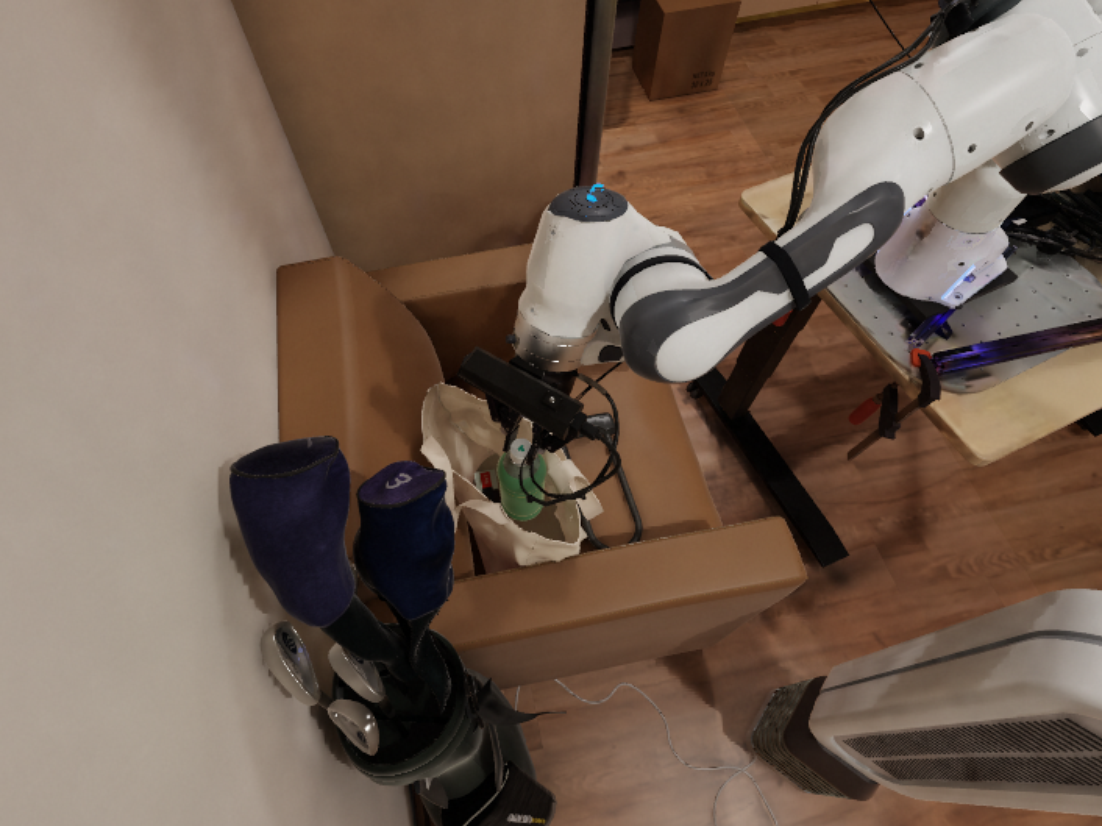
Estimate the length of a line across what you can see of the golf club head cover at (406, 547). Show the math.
Actual size ≈ 24.6 cm
Edge pixels: (402, 460), (413, 671)
Apparent size = √((413 - 402)² + (671 - 460)²) = 211 px
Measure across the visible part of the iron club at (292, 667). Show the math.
Actual size ≈ 9.8 cm
Edge pixels: (270, 626), (312, 705)
Apparent size = √((312 - 270)² + (705 - 626)²) = 89 px
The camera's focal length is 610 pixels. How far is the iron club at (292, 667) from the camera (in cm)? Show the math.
Distance from the camera = focal length · actual size / apparent size = 610 · 9.8 / 89 = 67.2 cm
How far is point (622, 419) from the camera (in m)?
1.294
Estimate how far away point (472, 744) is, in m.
0.824
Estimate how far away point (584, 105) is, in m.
1.501
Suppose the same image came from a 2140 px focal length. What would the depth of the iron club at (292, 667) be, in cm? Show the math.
Distance from the camera = focal length · actual size / apparent size = 2140 · 9.8 / 89 = 235.6 cm
